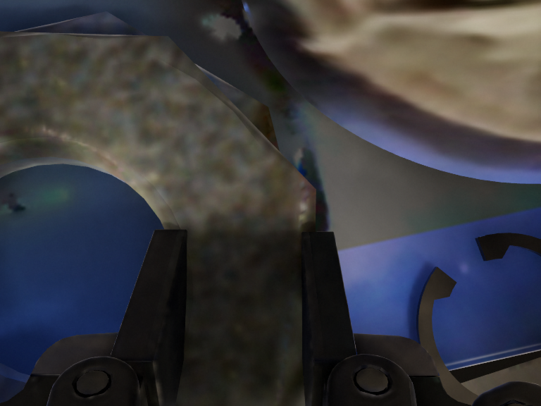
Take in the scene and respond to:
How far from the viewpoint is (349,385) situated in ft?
0.254

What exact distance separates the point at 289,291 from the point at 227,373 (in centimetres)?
2.0

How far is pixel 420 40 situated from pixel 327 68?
30 millimetres

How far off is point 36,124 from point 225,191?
0.042 meters

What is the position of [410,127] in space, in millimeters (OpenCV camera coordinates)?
(31, -17, 127)

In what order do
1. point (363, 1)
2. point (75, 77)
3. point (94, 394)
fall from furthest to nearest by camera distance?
point (75, 77)
point (363, 1)
point (94, 394)

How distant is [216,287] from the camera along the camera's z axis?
0.117 meters

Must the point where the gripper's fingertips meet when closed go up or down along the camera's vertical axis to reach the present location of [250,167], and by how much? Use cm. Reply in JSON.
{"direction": "up", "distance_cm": 2.2}

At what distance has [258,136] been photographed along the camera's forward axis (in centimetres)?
12.3

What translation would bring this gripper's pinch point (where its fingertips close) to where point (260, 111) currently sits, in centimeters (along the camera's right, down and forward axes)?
(0.3, -3.6, 1.5)

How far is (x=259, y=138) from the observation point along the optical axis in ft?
0.402

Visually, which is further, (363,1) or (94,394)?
(363,1)

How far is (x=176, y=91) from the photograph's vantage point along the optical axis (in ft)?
0.403

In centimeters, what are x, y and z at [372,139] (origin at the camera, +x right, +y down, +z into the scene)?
(2.4, -1.5, 13.6)

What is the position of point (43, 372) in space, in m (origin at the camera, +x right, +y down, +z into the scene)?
(-0.034, 0.026, 0.087)

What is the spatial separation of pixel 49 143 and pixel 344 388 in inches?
3.21

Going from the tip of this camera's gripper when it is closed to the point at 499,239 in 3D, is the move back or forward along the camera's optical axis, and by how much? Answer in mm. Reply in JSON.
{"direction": "forward", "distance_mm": 21}

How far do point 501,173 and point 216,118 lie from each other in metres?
0.066

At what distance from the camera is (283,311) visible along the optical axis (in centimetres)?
11.6

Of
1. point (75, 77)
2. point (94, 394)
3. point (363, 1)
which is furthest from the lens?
point (75, 77)

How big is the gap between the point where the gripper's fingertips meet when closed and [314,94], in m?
0.044

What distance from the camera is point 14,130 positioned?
122 millimetres

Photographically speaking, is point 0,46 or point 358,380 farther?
point 0,46

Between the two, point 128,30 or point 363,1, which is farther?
point 128,30

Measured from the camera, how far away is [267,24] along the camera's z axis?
0.135 m

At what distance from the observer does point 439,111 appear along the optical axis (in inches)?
4.37
